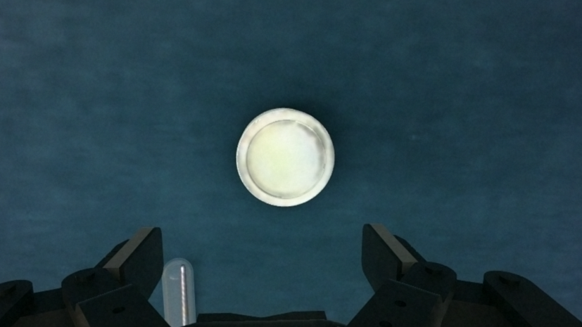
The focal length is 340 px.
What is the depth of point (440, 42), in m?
0.222
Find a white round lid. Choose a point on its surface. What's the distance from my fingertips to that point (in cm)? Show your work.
Where the fingertips would meet: pixel (263, 241), depth: about 14.8 cm
White round lid: pixel (293, 144), depth: about 19.9 cm
Forward = object depth - fingertip depth = 19.9 - 14.8 = 5.1 cm
Right of the fingertips: about 1.7 cm
Down from the fingertips: about -4.5 cm
Straight-line distance = sqrt(forward^2 + right^2 + down^2) = sqrt(5.1^2 + 1.7^2 + (-4.5)^2) = 7.0 cm
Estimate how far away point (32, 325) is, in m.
0.087
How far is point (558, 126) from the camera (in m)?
0.236
